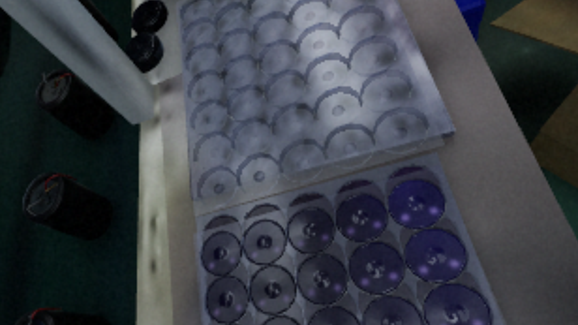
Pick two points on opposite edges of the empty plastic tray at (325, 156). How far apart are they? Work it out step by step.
Real size ≈ 24.5 cm
Edge pixels: (184, 98), (399, 36)
Size in the image = √((399 - 184)² + (98 - 36)²) = 224 px
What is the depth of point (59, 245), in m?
0.488
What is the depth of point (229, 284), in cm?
33.9
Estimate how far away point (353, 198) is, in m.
0.322
